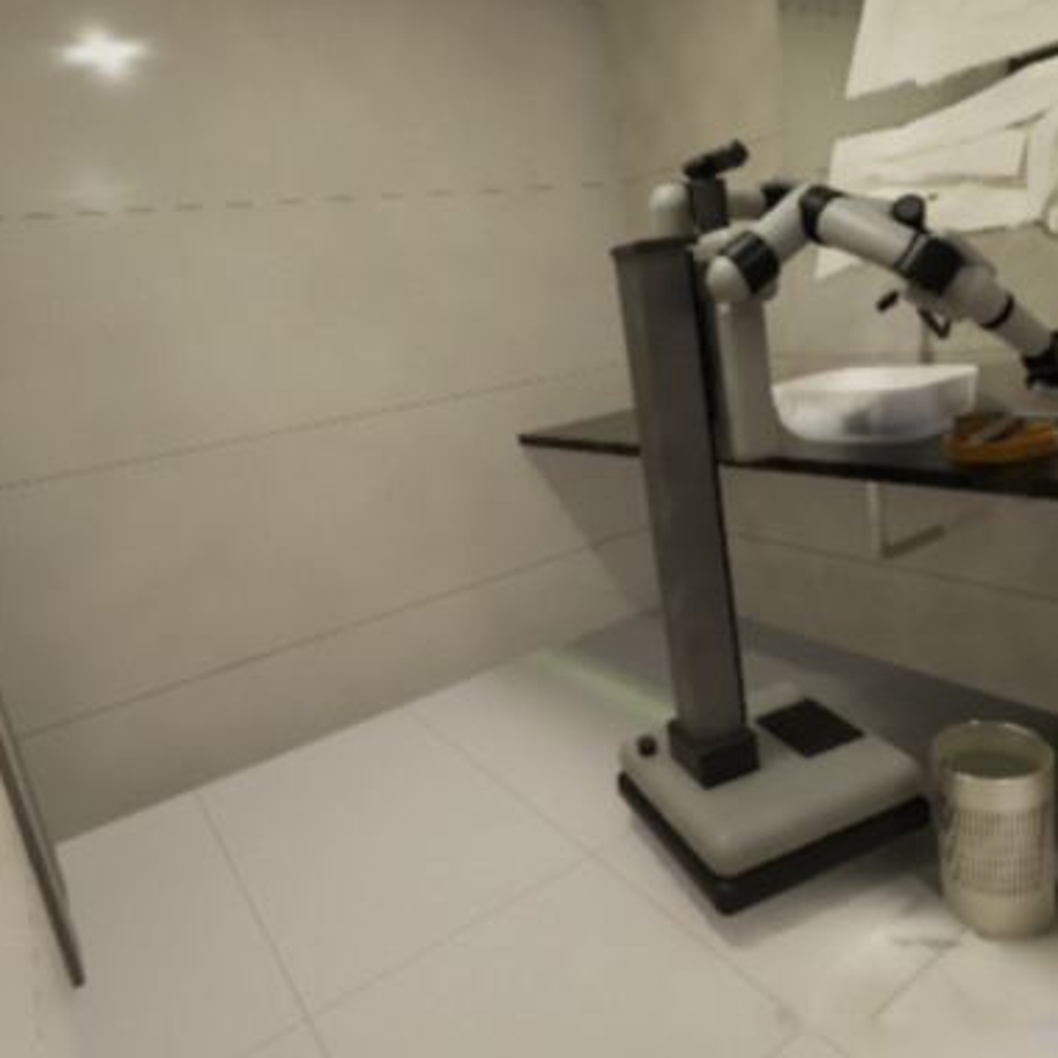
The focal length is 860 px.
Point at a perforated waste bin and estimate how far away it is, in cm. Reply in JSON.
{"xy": [984, 786], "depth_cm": 142.1}
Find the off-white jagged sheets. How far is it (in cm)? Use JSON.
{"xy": [973, 151], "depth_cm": 192.2}
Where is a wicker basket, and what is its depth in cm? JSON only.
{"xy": [1045, 444], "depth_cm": 160.4}
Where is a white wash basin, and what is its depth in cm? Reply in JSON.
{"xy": [858, 402], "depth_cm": 188.4}
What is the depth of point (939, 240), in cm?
123.3
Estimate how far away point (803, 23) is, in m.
2.226
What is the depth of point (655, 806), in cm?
175.2
